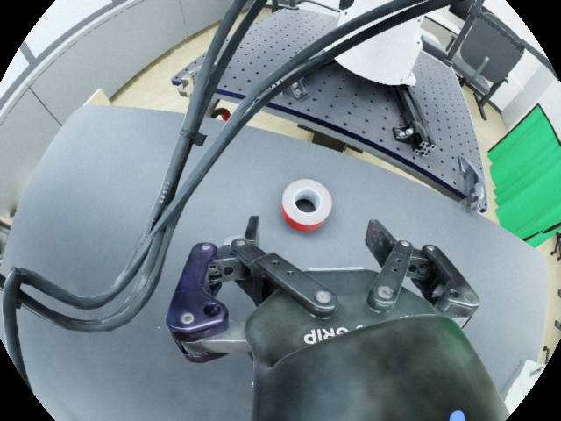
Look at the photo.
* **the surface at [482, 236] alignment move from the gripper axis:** Right: 31 centimeters / down: 6 centimeters.
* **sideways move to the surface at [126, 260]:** Left: 21 centimeters.
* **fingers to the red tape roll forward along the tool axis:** 5 centimeters.
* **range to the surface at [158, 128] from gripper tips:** 28 centimeters.
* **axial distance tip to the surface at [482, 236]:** 4 centimeters.
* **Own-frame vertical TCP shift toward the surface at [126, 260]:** Down.
